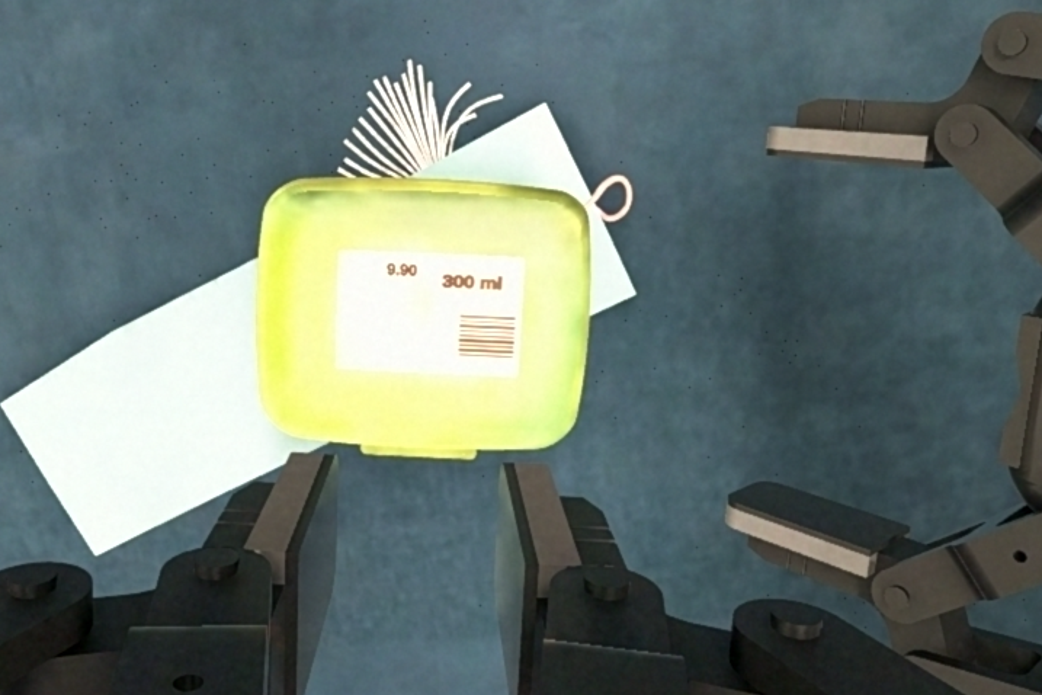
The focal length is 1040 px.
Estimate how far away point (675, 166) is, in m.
0.338
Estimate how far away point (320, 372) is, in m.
0.279
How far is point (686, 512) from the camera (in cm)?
35.7
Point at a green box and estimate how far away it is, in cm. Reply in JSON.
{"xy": [462, 303], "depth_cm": 27.4}
